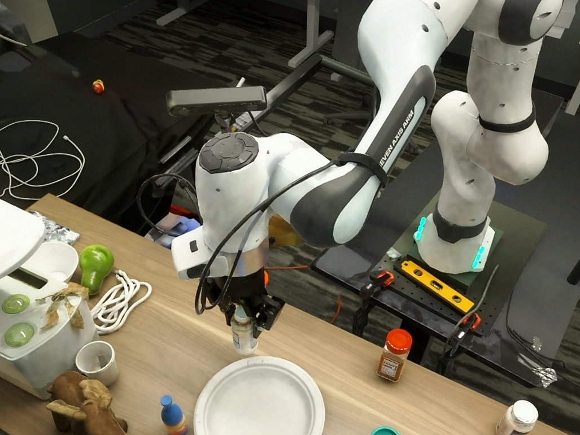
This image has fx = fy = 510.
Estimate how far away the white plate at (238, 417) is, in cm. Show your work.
Physical size: about 21.6 cm
Opposite edges: (193, 418), (324, 418)
Size in pixels = 324 - 193 = 131 px
Depth = focal length * physical size / size in pixels = 510 * 21.6 / 131 = 84.1 cm
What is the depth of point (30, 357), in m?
0.768
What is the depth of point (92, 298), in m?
1.012
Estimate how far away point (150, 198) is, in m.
1.618
